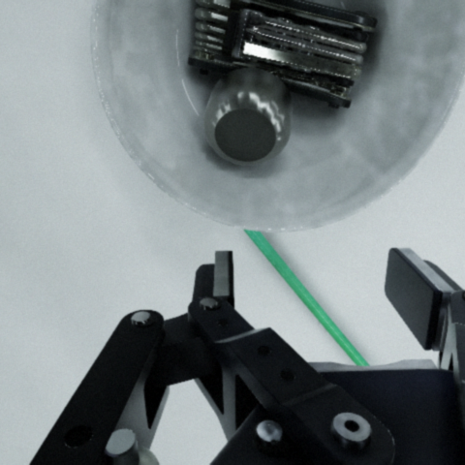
wrist-cam fingertip alignment to the black multitool ... left: 3 mm and up: 89 mm
remaining stroke from the fingertips to the green stick ... 97 mm
the black multitool distance along gripper axis ... 58 mm
